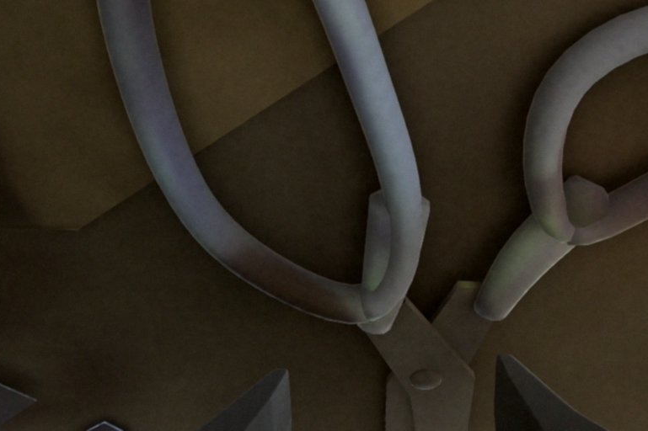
In the approach direction, what's the distance between the fingertips and the scissors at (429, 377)? Answer in cm.
Answer: 1 centimeter
right of the claw: the spot at (460, 317)?
Answer: yes
left shift needed to align gripper with the spot at (453, 337)?
Answer: no
Can you tell how far the spot at (460, 317) is from the camera? Answer in cm.
Answer: 14 centimeters
In the camera's picture, would you move the gripper up or down to point at the spot at (460, 317)?
Answer: up
